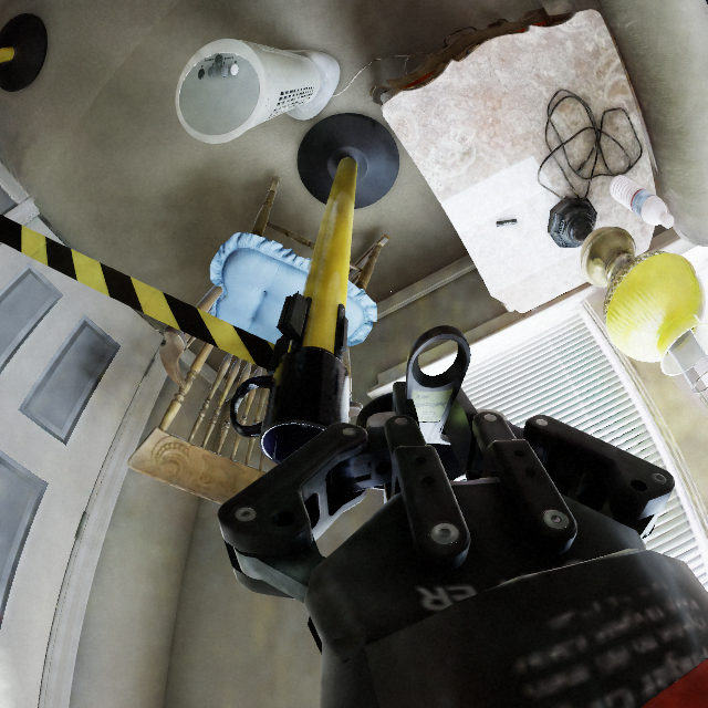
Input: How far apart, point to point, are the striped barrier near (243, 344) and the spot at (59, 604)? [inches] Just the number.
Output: 46.5
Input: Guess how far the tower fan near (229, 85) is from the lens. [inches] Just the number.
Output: 16.3
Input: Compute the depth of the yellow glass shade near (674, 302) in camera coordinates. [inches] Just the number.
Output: 15.4
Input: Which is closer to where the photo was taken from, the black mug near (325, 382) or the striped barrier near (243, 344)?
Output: black mug
